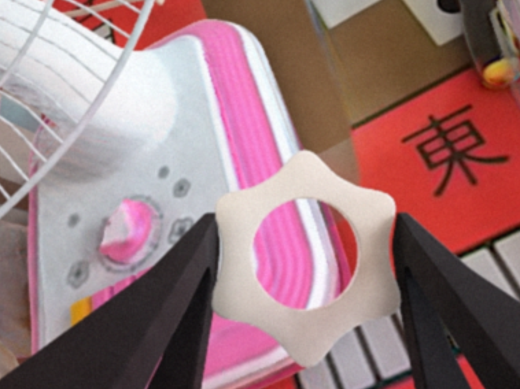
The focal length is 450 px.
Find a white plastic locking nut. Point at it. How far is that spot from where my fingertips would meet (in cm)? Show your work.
Where the fingertips would meet: pixel (306, 228), depth ≈ 12.9 cm
White plastic locking nut: pixel (303, 337), depth ≈ 11.7 cm
Ahead = object depth − fingertip depth = 11.7 − 12.9 = -1.2 cm
Right of the fingertips ≈ -0.1 cm
Down from the fingertips ≈ 2.6 cm
Total distance = √(ahead² + right² + down²) = √((-1.2)² + (-0.1)² + 2.6²) = 2.9 cm
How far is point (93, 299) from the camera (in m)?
0.270
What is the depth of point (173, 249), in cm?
10.1
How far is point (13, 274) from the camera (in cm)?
49.0
